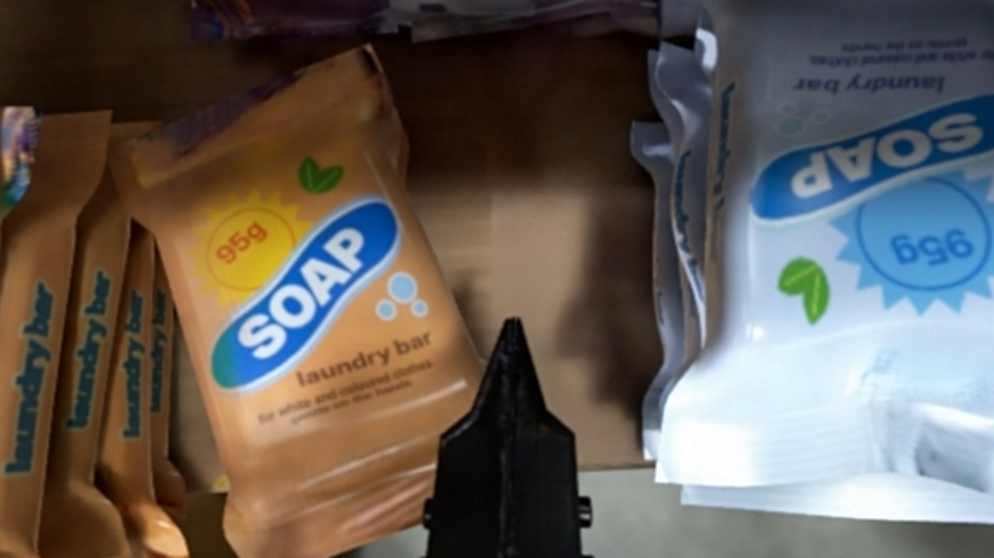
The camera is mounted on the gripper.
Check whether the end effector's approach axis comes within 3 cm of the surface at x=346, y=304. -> No
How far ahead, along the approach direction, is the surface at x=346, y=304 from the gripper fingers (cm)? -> 2.5
